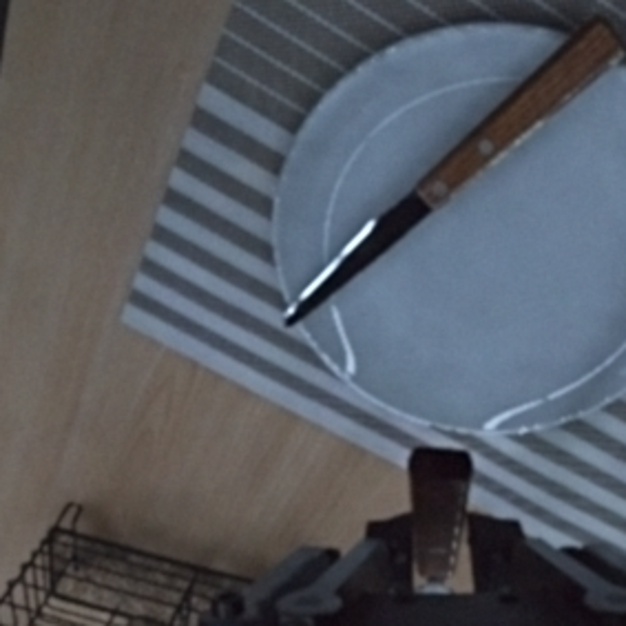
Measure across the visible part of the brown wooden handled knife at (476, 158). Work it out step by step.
Physical span ≈ 19.0 cm
Opposite edges: (302, 320), (616, 28)
Span in pixels = sqrt((616 - 302)^2 + (320 - 28)^2) = 429 px
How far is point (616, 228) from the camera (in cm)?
33.4
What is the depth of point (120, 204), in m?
0.375
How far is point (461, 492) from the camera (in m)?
0.198
